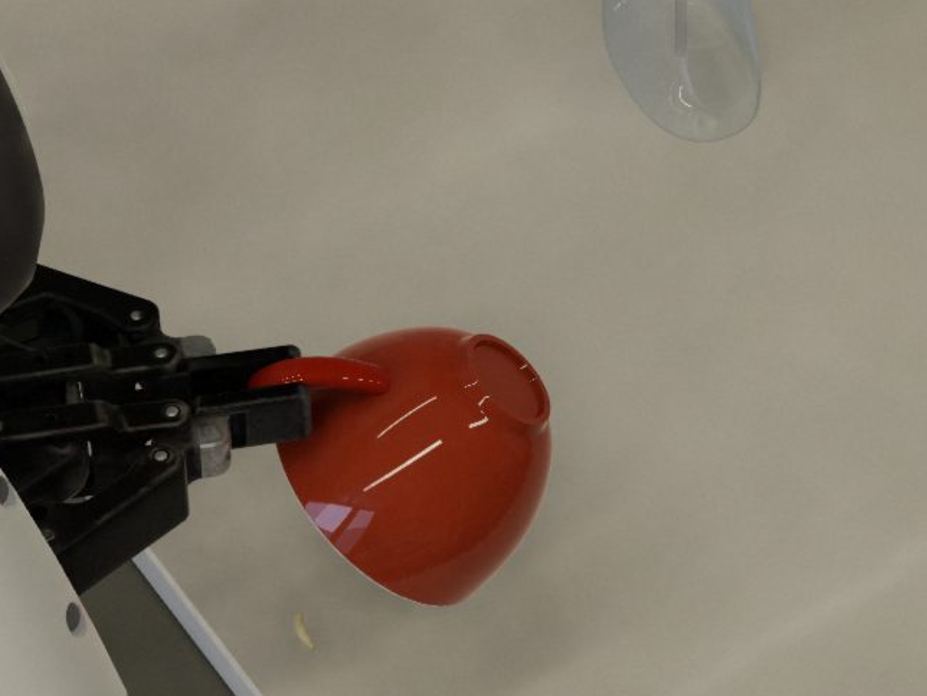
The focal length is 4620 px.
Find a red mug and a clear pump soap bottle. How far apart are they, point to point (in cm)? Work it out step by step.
Red mug: pixel (416, 411), depth: about 149.8 cm
Clear pump soap bottle: pixel (708, 29), depth: about 167.9 cm
Offset across the image: about 17.4 cm
Depth offset = 167.9 - 149.8 = 18.1 cm
Straight-line distance = sqrt(offset across the image^2 + depth offset^2) = sqrt(17.4^2 + 18.1^2) = 25.1 cm
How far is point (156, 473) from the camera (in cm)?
146.4
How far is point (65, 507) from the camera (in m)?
1.455
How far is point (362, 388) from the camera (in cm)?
149.9
